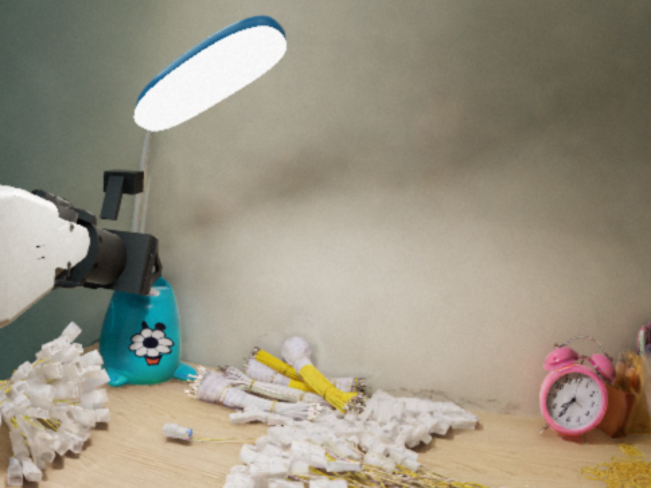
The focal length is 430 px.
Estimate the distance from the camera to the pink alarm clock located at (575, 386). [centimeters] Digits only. 45.7
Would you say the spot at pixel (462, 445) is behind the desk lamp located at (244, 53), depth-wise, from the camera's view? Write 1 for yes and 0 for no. 1
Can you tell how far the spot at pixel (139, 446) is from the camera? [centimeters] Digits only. 35.3
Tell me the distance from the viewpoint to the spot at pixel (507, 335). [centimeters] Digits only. 53.6
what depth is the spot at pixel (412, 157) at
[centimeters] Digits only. 54.8
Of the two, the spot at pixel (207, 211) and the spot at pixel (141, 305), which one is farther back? spot at pixel (207, 211)
